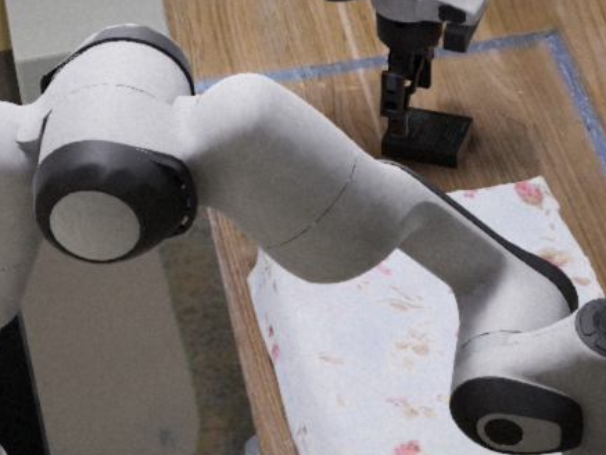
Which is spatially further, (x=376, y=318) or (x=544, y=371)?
(x=376, y=318)

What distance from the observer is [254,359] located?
2415 millimetres

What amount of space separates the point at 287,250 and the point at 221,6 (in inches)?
46.60

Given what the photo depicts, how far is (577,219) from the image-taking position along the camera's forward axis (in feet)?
8.356

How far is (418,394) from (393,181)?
0.539 m

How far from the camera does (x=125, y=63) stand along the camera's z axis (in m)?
1.739

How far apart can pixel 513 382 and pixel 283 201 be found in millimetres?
262

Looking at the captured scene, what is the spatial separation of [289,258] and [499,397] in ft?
0.716

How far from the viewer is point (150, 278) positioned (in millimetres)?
3789

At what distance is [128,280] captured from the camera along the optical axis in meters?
3.787

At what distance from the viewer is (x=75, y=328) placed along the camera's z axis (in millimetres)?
3712

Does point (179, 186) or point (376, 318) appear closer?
point (179, 186)

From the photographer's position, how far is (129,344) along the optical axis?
12.063 feet

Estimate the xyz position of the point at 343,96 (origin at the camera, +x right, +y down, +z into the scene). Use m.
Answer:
(0.048, -0.158, 2.731)

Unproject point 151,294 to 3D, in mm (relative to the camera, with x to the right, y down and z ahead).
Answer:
(-250, 111, 3759)

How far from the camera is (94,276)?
3.799m

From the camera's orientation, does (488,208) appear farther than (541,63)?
No

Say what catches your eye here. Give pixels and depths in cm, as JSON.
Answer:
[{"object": "flat black package", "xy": [438, 132], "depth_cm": 263.7}]
